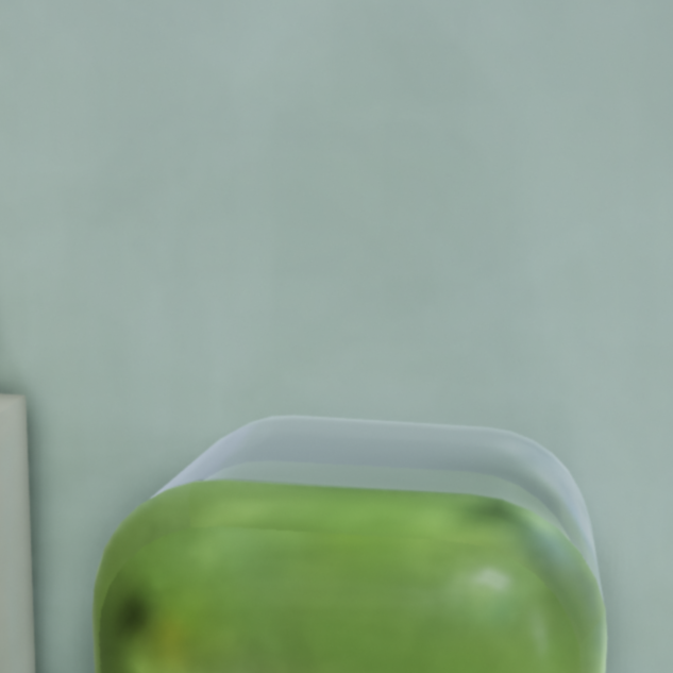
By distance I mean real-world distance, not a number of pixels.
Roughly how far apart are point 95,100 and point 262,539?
0.059m

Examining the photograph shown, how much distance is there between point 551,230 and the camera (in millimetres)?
160

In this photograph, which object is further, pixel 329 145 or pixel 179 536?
pixel 329 145

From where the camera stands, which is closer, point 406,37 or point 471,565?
point 471,565

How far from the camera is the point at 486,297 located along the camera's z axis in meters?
0.163

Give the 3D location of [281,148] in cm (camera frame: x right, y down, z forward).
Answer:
(-0.6, -2.0, 16.3)

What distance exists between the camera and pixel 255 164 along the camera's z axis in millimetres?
164

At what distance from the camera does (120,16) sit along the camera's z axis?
16.3cm

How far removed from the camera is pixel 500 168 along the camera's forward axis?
6.28 inches

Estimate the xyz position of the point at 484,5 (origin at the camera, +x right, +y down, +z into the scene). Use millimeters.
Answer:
(15, -33, 156)

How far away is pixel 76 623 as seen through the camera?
17.8cm

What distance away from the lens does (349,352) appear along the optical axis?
166mm

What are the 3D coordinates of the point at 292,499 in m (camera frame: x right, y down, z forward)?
(-0.004, 0.014, 0.132)

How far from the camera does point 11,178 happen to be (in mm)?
168

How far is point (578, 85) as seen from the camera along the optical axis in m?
0.157

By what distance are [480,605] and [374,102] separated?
0.192ft

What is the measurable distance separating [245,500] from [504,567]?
0.076 ft

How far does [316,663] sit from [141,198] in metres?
0.061

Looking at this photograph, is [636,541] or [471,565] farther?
[636,541]
